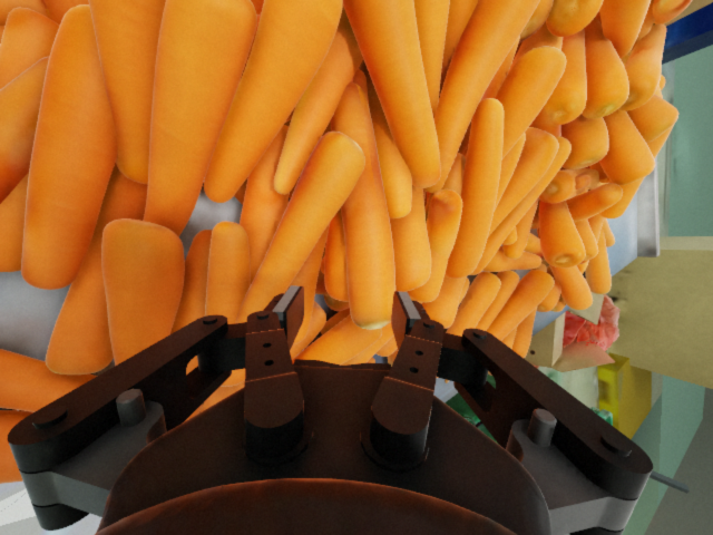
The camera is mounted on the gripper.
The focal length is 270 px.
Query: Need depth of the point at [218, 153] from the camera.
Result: about 194 millimeters
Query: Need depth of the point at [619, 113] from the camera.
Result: about 340 millimeters
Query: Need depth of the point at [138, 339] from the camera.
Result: about 198 millimeters
